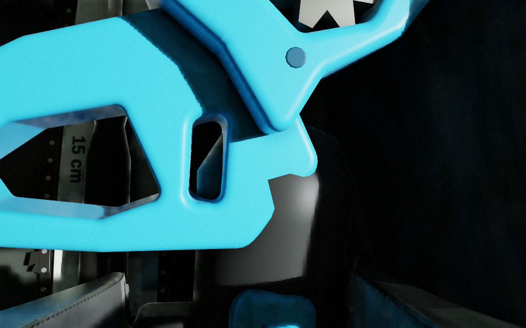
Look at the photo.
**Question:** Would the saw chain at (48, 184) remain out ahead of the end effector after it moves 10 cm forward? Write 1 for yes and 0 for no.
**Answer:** 0

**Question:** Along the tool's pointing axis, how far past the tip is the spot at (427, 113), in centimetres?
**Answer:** 1.5 cm

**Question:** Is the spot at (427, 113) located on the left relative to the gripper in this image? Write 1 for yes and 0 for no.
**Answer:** 0

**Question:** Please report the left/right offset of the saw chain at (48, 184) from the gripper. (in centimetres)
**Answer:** left 7.2 cm

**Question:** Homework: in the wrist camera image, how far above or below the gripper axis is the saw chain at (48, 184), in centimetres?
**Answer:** up 0.7 cm

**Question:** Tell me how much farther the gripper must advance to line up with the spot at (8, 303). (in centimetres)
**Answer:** 4.0 cm

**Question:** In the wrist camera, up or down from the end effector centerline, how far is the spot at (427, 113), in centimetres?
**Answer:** up 4.0 cm

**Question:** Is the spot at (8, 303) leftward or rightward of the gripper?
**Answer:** left

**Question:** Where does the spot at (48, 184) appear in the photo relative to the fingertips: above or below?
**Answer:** above

